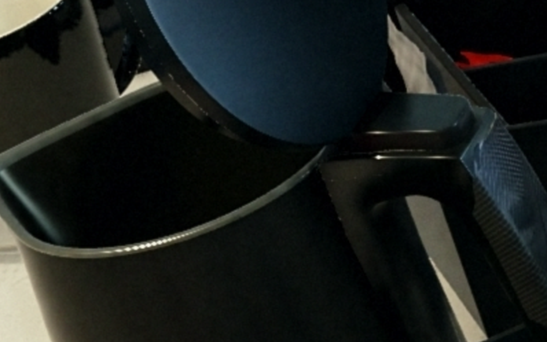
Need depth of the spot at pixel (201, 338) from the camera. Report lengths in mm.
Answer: 865 millimeters
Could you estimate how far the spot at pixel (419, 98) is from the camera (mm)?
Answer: 864 millimeters
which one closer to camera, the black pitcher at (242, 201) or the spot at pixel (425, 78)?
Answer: the black pitcher at (242, 201)
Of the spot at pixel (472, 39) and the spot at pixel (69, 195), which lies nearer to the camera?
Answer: the spot at pixel (69, 195)
